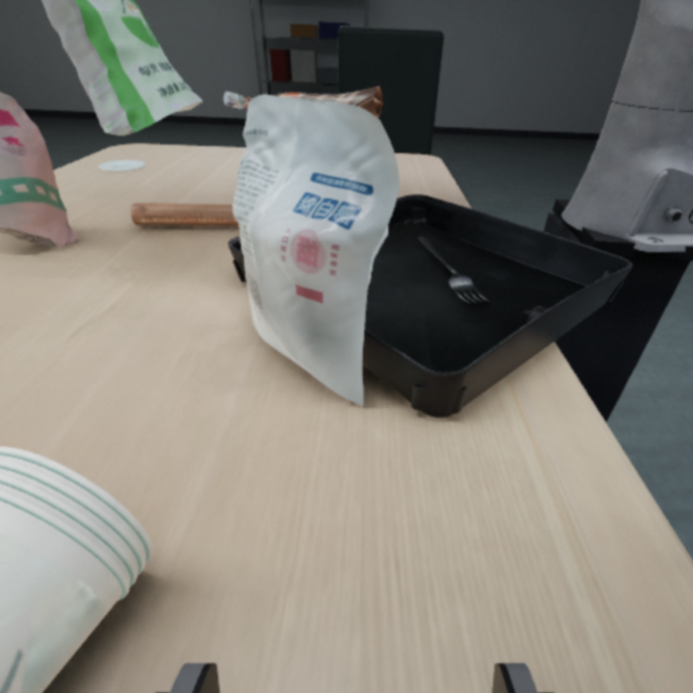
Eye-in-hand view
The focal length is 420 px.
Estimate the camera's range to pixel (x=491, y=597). 7.1 in.
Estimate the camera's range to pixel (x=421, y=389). 10.1 in.
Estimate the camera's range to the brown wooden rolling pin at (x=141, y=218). 21.0 in.
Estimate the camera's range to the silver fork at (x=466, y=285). 16.0 in.
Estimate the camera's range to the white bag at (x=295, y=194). 9.8 in.
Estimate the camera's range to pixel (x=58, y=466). 6.0 in.
